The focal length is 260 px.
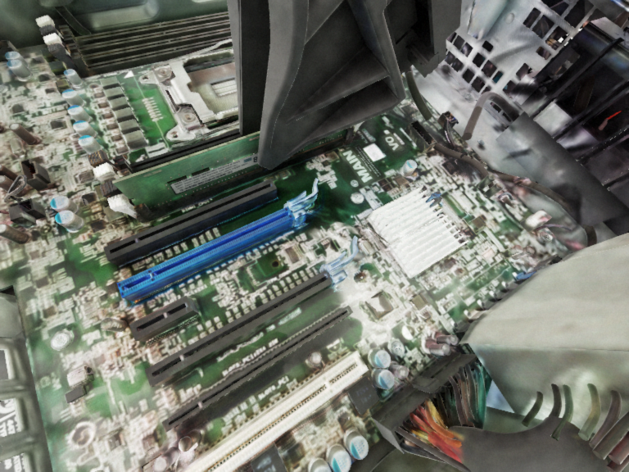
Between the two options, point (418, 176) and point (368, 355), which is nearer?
point (368, 355)

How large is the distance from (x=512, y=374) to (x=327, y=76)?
0.135m

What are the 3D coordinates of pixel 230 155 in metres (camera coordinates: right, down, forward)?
(-0.044, -0.043, 0.139)

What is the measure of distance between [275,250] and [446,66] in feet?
0.816

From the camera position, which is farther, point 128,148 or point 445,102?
point 445,102

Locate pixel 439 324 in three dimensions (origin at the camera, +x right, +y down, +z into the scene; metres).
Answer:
(0.068, 0.048, 0.142)

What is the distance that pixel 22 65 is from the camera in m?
0.168

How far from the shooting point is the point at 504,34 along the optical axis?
0.205 metres

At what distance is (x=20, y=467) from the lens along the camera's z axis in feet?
0.334

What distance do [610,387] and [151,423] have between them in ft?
0.510

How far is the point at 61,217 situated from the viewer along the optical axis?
5.14 inches

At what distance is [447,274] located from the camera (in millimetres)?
155

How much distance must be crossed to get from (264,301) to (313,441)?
0.212 ft

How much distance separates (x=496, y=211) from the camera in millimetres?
179

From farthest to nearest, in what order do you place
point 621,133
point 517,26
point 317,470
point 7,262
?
point 517,26
point 621,133
point 7,262
point 317,470

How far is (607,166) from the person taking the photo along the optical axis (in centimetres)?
15.7

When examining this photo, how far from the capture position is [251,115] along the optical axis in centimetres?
14.3

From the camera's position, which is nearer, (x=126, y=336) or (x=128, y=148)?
(x=126, y=336)

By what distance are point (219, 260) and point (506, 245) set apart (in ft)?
0.580

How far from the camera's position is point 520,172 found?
0.210m

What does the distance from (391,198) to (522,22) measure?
0.169 m

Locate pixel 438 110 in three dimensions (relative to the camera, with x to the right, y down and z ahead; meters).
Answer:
(0.108, -0.109, 0.228)

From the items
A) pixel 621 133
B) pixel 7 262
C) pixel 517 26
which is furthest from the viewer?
pixel 517 26
